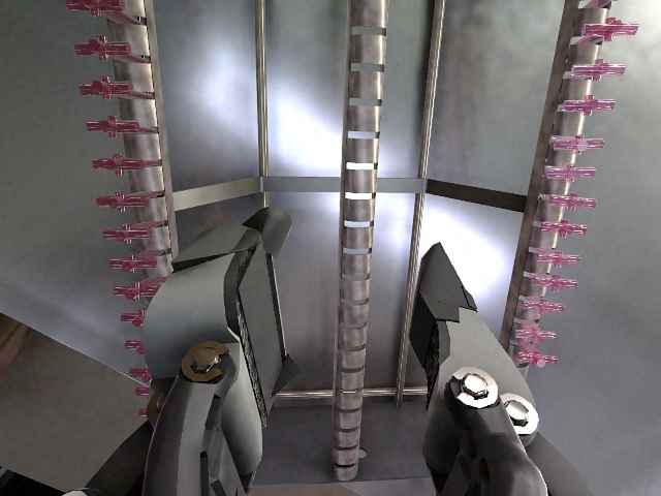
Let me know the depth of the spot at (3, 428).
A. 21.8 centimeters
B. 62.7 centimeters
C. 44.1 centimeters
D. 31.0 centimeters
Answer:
C
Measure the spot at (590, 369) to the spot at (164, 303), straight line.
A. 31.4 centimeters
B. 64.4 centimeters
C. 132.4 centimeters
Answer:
A
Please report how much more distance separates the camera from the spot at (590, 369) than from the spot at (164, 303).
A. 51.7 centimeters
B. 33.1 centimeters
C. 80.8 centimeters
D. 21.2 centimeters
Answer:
D
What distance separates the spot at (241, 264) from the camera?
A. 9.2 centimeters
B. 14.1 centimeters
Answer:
A
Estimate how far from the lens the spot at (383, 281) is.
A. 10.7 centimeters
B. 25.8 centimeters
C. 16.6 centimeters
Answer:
B
